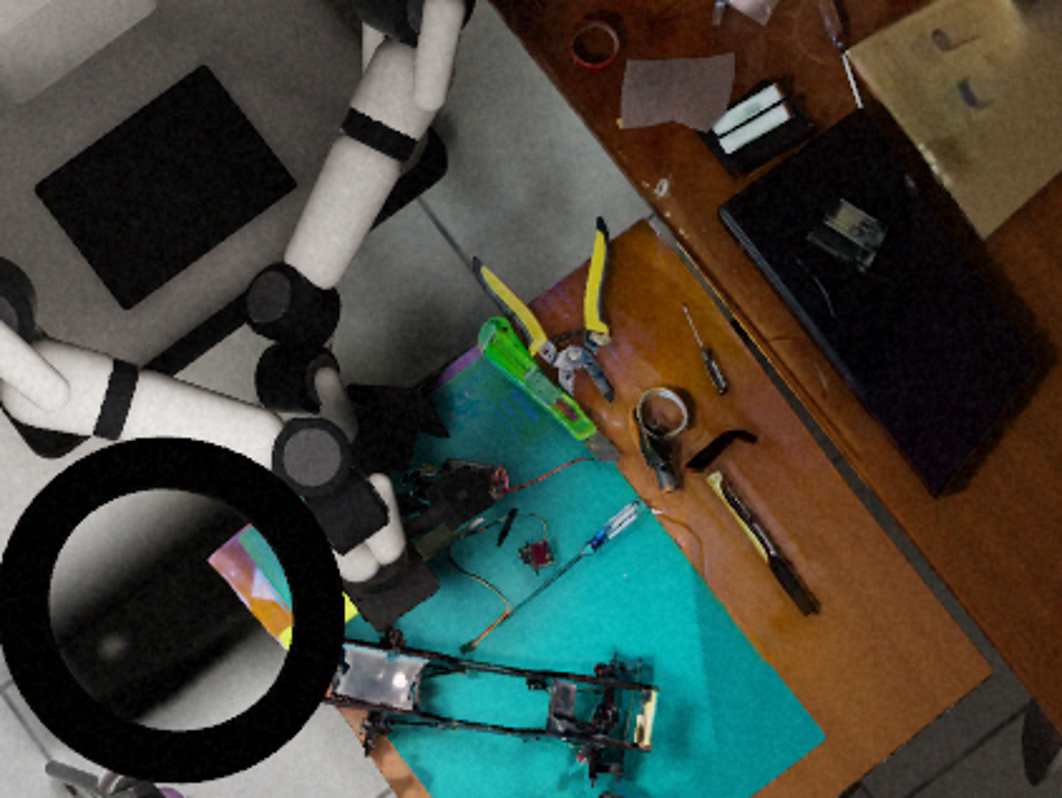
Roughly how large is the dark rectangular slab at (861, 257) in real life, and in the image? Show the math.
Physical size ~ 30.0 cm
Edge pixels: (785, 158), (993, 426)
Size in pixels = sqrt((993 - 785)**2 + (426 - 158)**2) = 339 px
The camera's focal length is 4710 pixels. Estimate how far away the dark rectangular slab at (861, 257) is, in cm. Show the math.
Distance = focal length * physical size / size in pixels = 4710 * 30.0 / 339 = 416.8 cm
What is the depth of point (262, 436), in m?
3.732
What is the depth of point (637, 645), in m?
4.073
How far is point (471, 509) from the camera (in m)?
3.879
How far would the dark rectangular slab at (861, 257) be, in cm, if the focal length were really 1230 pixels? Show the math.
Distance = focal length * physical size / size in pixels = 1230 * 30.0 / 339 = 108.8 cm
